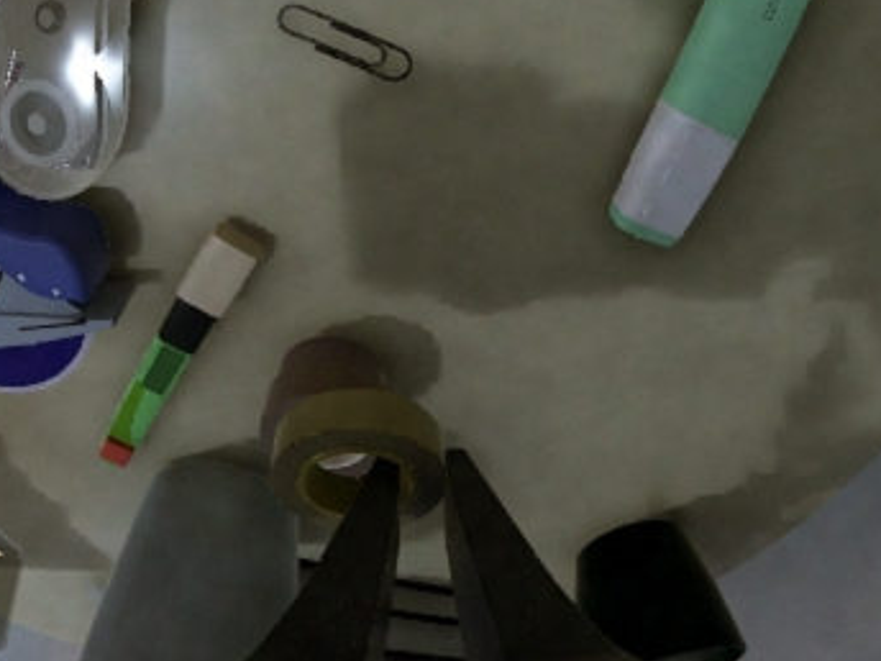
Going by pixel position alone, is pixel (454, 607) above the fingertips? no
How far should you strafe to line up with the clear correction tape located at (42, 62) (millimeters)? 87 millimetres to the left
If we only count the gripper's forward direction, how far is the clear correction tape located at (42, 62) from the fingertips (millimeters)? 38 millimetres
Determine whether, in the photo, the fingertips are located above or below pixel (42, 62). below
